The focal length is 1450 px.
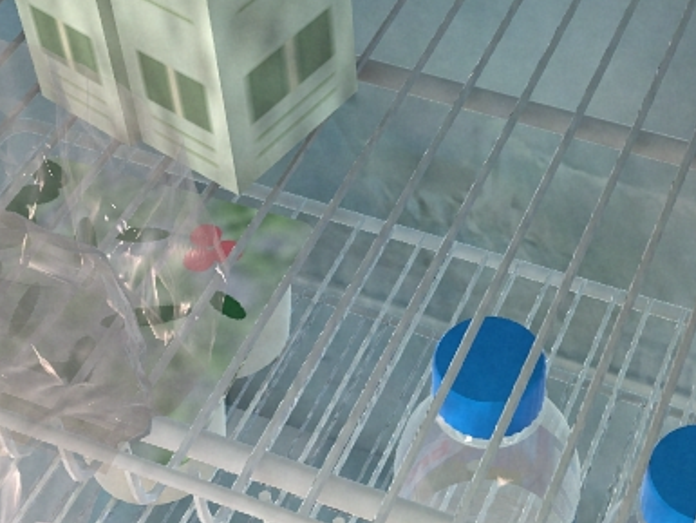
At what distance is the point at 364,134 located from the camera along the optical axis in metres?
0.830

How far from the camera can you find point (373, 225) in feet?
2.142

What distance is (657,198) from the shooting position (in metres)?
0.766

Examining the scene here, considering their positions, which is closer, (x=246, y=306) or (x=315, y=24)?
(x=315, y=24)

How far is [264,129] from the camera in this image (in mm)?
346

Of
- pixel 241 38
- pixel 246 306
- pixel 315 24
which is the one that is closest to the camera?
pixel 241 38

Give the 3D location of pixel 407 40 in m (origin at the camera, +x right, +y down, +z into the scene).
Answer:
(0.031, -0.116, 0.762)

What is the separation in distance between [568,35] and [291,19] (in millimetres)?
401

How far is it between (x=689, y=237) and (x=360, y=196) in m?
0.203

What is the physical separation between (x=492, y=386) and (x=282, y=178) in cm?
7.7

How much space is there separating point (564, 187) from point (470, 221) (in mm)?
74

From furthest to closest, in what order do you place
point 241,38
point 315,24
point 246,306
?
point 246,306, point 315,24, point 241,38

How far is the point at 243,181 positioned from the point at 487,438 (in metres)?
0.096

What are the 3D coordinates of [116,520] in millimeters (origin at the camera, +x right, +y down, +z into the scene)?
(-158, 177, 1004)

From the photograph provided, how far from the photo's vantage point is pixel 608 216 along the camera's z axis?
792 millimetres

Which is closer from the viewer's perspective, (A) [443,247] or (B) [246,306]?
(A) [443,247]

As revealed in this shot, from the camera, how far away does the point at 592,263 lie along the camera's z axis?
0.826m

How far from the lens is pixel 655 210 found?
0.774 m

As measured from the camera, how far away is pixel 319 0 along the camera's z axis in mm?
340

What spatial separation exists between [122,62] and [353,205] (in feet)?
1.766

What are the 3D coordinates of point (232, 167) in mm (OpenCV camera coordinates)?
(-27, -22, 344)

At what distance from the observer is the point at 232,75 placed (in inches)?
12.81

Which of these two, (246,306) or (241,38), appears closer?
(241,38)
